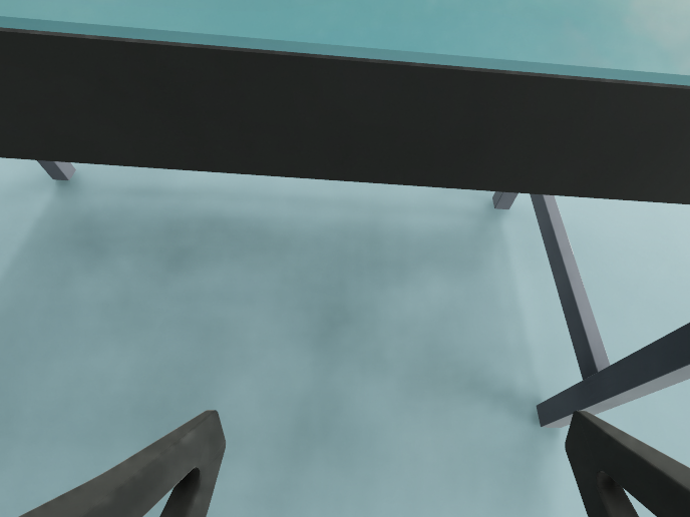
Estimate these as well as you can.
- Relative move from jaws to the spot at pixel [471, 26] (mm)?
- right 25 mm, then up 106 mm, then forward 70 mm
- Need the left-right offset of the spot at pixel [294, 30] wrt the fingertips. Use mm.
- left 31 mm
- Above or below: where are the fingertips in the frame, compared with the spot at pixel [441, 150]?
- below
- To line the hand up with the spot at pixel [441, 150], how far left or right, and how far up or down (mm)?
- right 18 mm, then up 68 mm
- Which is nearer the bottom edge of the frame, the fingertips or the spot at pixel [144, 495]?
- the spot at pixel [144, 495]
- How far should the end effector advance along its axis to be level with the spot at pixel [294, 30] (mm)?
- 56 mm
